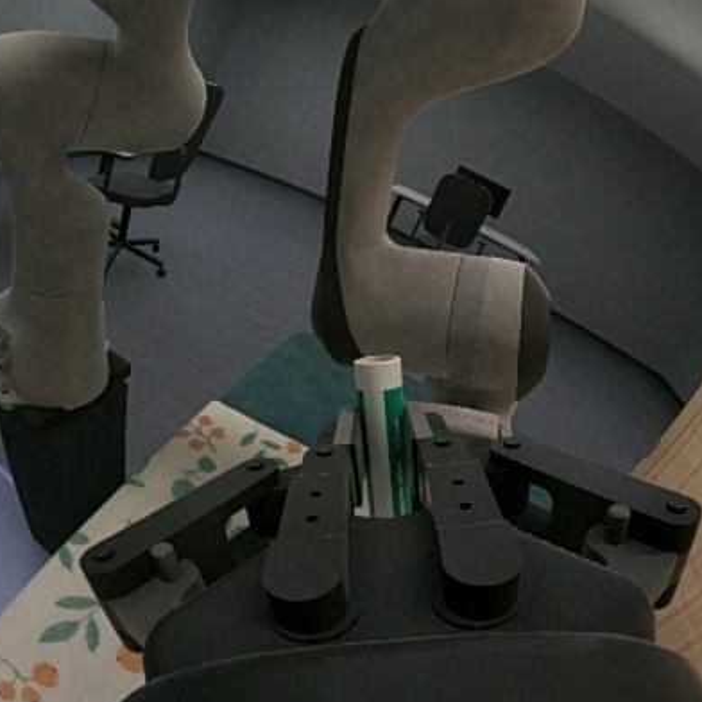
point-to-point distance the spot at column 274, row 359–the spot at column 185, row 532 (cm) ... 62.1
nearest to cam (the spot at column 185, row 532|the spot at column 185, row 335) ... spot at column 185, row 532
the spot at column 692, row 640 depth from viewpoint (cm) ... 39.3
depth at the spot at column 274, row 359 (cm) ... 69.5
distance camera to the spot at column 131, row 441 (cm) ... 128.0
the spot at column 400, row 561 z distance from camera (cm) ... 6.7
